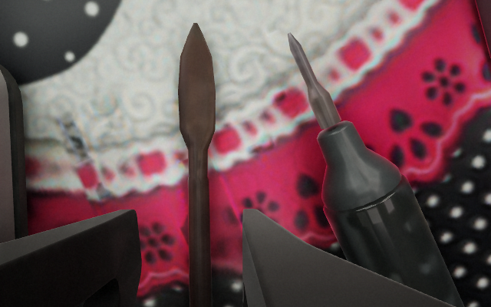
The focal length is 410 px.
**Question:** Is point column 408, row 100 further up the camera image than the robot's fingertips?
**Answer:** yes

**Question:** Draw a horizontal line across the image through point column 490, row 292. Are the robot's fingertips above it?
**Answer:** yes

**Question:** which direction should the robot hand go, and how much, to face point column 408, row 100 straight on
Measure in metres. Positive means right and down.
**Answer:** (0.046, -0.025)

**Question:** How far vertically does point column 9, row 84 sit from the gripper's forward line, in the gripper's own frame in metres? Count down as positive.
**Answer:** -0.030

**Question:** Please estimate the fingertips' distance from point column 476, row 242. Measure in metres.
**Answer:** 0.064

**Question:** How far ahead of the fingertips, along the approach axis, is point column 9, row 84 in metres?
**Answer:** 0.010

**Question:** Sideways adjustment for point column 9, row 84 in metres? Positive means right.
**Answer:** -0.036

